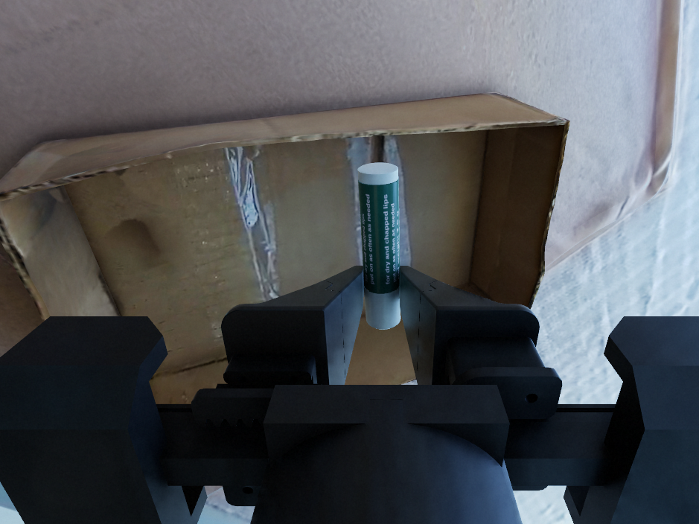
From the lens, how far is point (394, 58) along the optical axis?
9.20 inches

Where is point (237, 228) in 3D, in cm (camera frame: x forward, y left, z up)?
(25.9, 6.7, 2.2)

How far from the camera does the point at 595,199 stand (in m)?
0.358

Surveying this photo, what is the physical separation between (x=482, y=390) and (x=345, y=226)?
20.5 centimetres

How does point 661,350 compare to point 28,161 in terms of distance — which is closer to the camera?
point 661,350

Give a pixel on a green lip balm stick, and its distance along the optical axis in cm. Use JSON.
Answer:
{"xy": [385, 202], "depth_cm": 15.8}

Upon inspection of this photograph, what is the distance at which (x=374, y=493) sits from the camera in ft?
0.233

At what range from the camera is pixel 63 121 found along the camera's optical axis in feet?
0.668

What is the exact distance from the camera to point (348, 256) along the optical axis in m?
0.298

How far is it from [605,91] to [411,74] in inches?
6.71

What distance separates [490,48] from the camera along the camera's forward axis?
0.248m

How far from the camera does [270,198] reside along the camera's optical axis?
0.837 ft

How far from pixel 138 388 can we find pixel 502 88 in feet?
0.883

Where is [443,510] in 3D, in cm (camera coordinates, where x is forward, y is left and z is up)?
(6.9, -1.5, -4.0)

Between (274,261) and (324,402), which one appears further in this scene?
(274,261)

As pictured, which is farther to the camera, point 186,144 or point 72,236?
point 72,236

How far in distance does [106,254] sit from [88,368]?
16.6 centimetres

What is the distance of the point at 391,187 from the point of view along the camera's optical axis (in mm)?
157
